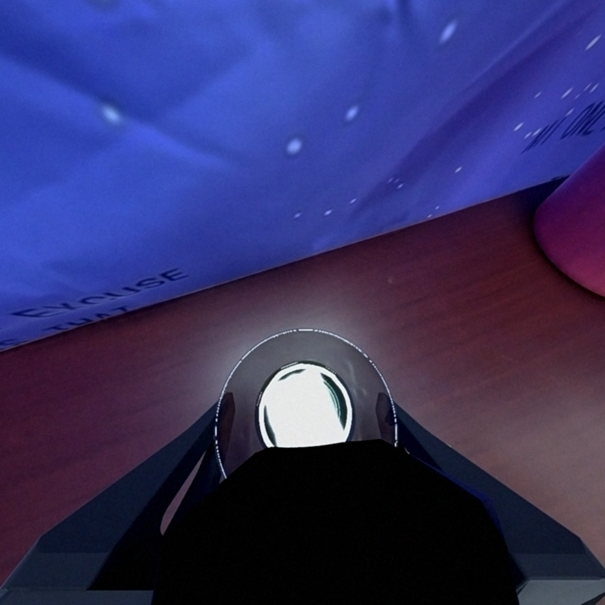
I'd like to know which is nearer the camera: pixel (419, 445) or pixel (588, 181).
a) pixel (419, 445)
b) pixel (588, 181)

a)

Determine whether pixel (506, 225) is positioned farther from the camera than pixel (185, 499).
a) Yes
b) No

a)

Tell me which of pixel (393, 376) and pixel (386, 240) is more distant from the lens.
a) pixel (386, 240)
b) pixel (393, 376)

a)

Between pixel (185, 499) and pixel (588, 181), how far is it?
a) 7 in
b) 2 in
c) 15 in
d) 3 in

c)

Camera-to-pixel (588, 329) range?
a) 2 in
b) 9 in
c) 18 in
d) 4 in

b)

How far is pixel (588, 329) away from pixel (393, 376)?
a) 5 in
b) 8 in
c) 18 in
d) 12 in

b)

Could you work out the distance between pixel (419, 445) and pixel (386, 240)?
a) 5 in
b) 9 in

b)

